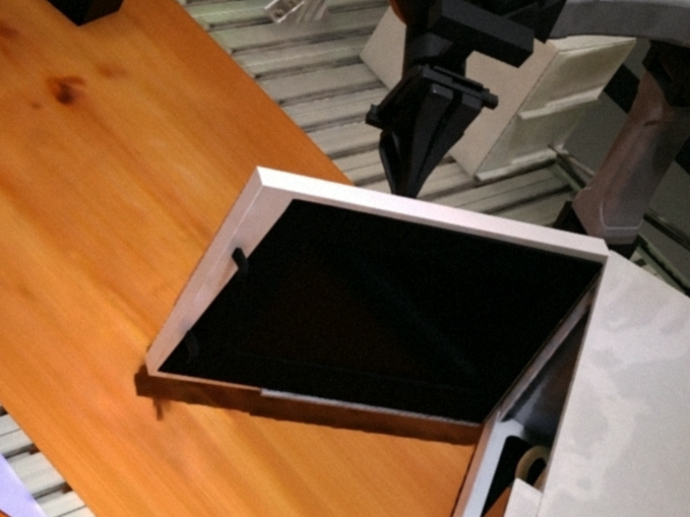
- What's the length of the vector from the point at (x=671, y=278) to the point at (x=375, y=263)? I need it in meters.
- 0.75 metres
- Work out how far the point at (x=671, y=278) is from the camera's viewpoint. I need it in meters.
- 2.21 metres
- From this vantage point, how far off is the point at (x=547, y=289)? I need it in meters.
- 1.64 metres
